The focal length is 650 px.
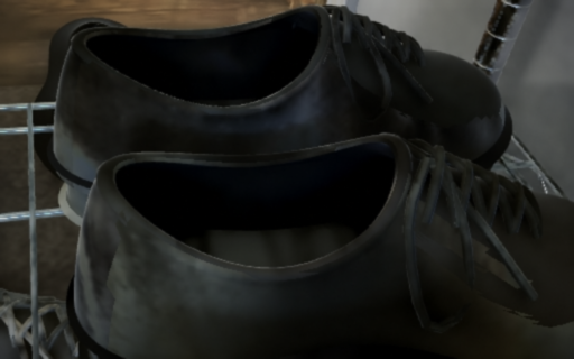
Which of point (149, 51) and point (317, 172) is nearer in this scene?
point (317, 172)

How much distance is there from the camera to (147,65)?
0.352 meters

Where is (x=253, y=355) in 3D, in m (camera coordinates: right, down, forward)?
(-0.013, 0.069, 0.254)

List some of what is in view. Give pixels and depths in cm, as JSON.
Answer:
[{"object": "wire shelf", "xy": [29, 108], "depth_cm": 40.2}]

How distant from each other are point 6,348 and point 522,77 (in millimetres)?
397

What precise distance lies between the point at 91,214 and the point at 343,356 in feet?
0.384

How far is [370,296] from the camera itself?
0.838 feet

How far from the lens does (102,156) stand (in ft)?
0.993

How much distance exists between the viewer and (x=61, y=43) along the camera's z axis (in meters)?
0.698

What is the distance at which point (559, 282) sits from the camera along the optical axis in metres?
0.278

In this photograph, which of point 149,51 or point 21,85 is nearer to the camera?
point 149,51

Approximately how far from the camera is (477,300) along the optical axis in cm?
26.1

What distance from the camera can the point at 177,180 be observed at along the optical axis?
27.6cm

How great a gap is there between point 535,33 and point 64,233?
398 millimetres

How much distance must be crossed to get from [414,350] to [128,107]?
6.42 inches

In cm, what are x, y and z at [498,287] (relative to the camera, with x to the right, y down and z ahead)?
(8.6, 4.4, 26.6)

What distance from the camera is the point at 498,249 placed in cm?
26.1

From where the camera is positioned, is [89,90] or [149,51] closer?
[89,90]
